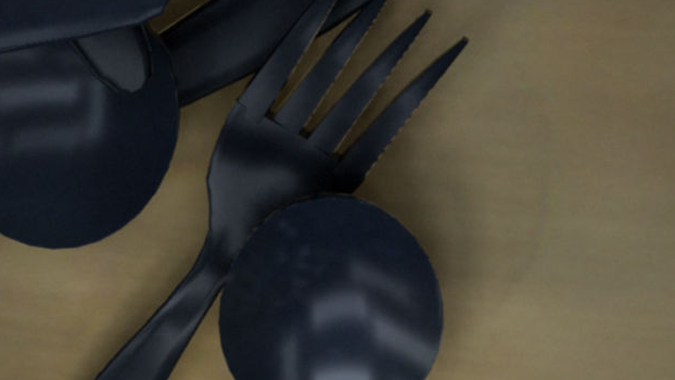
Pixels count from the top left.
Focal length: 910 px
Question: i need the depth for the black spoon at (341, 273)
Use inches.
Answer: 6.0 in.

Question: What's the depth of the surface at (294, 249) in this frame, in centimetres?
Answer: 14.6 cm.

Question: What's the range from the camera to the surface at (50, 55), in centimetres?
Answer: 13.7 cm.

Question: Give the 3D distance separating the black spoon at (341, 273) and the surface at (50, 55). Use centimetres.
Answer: 5.8 cm.

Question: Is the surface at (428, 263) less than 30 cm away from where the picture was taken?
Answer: Yep.

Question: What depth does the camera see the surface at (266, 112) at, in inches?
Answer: 5.5 in.

